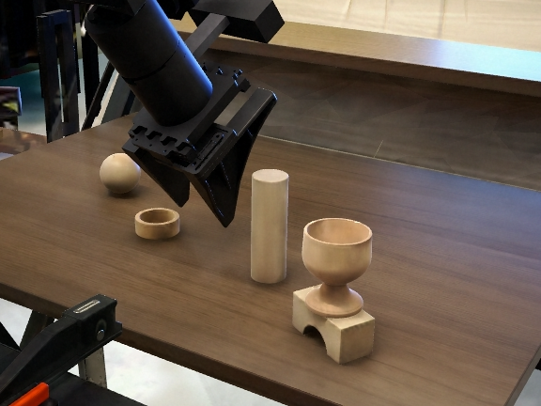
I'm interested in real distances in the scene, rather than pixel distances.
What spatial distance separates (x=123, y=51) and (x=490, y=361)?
349mm

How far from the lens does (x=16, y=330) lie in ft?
6.340

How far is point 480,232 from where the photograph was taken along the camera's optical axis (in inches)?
30.94

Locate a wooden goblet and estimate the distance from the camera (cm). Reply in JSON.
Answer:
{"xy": [341, 241], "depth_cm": 59.4}

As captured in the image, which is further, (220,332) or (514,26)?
(514,26)

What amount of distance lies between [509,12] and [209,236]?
46.6cm

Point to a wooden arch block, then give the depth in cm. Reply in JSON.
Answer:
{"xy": [356, 335], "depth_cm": 57.3}

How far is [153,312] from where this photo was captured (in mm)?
638

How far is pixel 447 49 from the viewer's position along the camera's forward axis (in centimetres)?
93.2

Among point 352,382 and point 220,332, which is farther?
point 220,332

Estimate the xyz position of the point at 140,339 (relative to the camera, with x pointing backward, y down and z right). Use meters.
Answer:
(-0.612, 0.100, -0.096)

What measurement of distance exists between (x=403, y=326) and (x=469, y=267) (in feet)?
0.405

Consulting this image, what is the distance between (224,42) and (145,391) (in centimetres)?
97.1

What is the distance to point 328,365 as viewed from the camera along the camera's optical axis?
575mm

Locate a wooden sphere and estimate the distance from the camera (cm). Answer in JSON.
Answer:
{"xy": [113, 171], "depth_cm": 83.9}

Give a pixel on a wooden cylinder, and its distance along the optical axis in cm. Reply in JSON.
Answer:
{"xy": [264, 192], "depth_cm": 65.3}

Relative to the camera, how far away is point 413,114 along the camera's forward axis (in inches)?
38.49

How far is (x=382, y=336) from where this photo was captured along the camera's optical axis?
2.001ft

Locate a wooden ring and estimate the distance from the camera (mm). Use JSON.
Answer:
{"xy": [150, 227], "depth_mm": 754}

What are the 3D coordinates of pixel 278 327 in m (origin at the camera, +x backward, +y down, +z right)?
(-0.620, 0.093, 0.006)

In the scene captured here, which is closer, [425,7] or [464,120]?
[464,120]

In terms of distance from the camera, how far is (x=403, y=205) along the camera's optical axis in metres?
0.846
